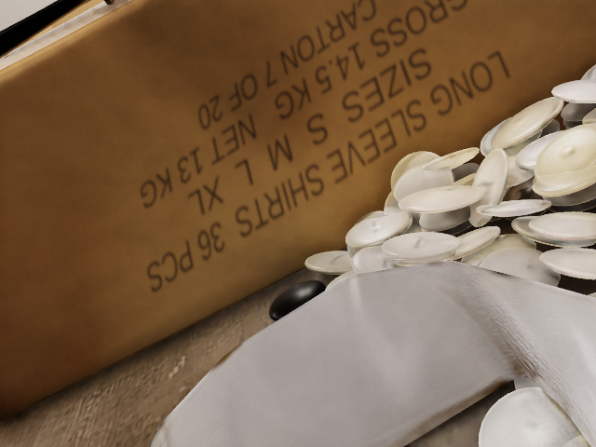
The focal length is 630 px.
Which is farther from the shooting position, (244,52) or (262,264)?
(262,264)

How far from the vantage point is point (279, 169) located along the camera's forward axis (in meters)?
0.414

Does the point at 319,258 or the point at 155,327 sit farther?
the point at 155,327

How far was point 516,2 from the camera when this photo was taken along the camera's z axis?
39.7 cm

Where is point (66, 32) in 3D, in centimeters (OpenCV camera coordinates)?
(-17.6, -14.5, 48.1)

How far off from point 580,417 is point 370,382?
0.308ft

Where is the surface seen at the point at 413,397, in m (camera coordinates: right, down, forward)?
(0.049, 0.074, 0.268)

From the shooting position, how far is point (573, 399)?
0.675 feet

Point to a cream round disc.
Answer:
[566, 145]

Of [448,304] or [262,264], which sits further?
[262,264]

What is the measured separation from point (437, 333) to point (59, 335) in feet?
0.931

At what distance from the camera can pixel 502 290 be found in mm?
236

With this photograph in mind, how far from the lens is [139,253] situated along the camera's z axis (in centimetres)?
42.2

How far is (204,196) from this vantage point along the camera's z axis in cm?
41.4

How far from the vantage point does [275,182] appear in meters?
0.417

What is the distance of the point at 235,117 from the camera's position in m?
0.398

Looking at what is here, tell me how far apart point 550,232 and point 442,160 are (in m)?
0.095

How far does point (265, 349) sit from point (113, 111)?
0.633 ft
